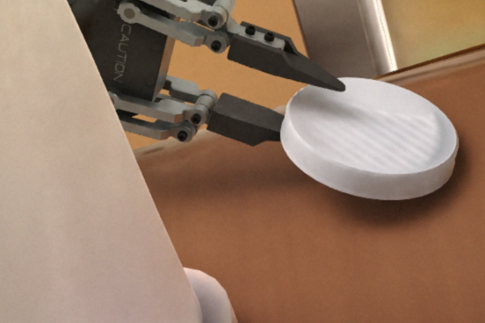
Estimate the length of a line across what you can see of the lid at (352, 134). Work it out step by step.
True span ≈ 8.6 cm
Opposite edges: (284, 117), (455, 160)
Span in the image = √((455 − 284)² + (160 − 117)²) = 176 px
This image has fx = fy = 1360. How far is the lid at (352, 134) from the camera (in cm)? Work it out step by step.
Depth = focal length × true span / span in the image = 1360 × 8.6 / 176 = 66.5 cm
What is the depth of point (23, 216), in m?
0.369
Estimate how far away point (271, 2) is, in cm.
100.2
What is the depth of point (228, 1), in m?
0.671
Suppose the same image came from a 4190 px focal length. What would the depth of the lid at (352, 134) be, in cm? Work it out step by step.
Depth = focal length × true span / span in the image = 4190 × 8.6 / 176 = 204.7 cm
